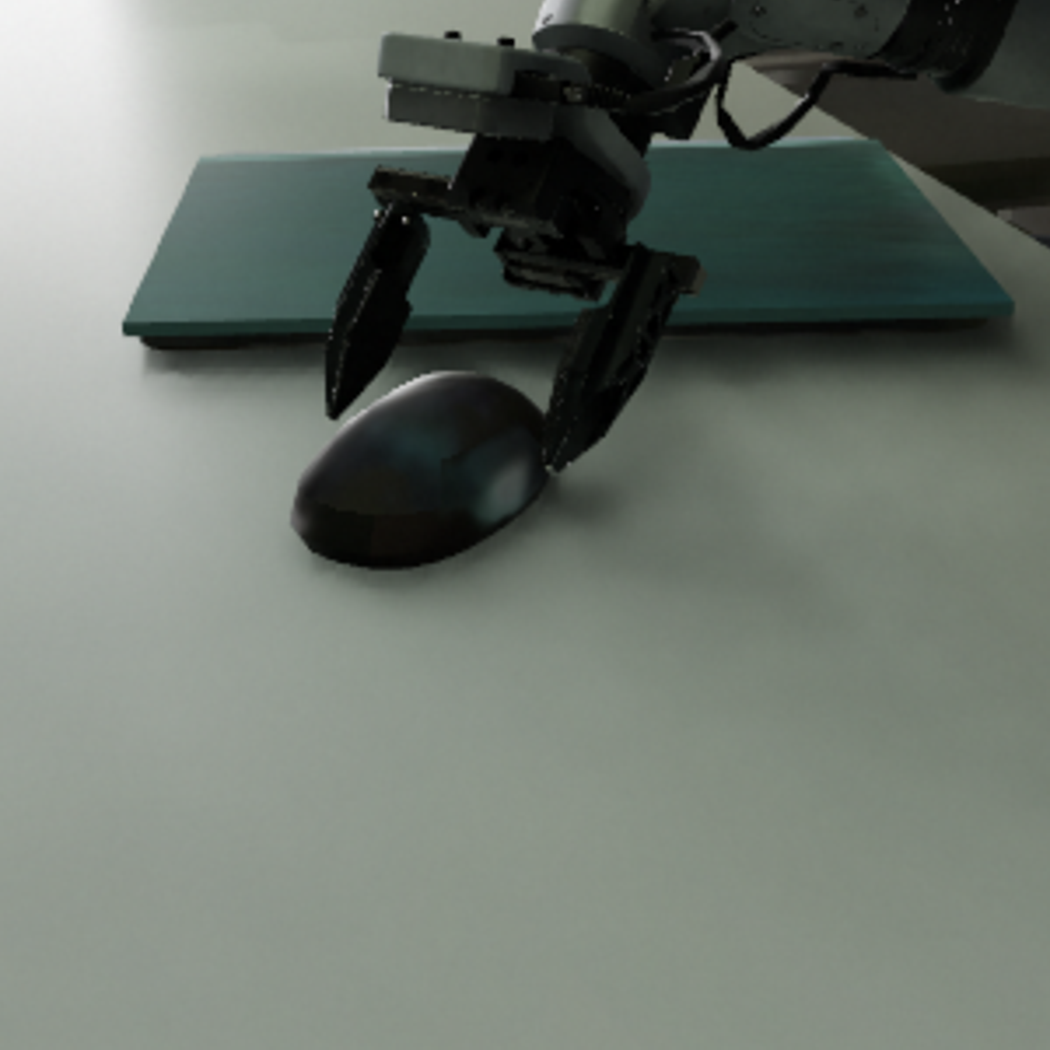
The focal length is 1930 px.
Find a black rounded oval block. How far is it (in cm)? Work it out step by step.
Pixel: (477, 453)
Opposite edges: (374, 405), (470, 549)
Apparent span = √((470 - 374)² + (549 - 405)²) = 173 px
Actual span ≈ 5.6 cm
Distance = focal length · actual span / apparent span = 1930 · 5.6 / 173 = 62.5 cm
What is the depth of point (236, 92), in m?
1.21
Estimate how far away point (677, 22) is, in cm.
65.6
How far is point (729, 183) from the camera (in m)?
0.90
